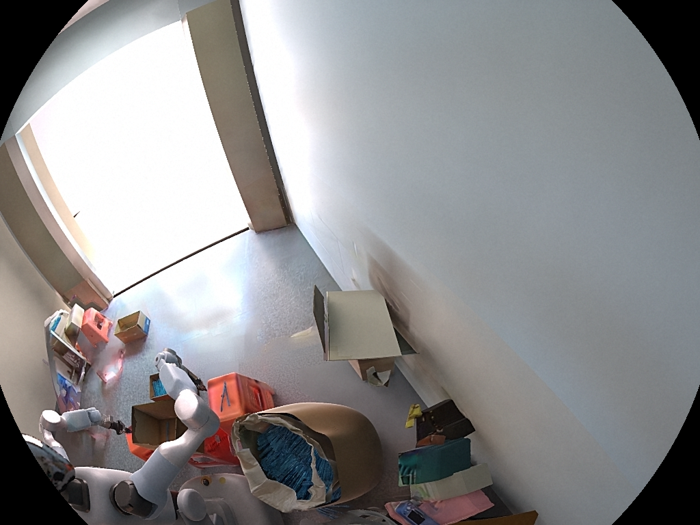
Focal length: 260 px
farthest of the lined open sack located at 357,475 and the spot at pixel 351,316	spot at pixel 351,316
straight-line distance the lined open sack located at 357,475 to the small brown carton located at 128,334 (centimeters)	235.0
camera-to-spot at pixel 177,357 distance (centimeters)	81.6
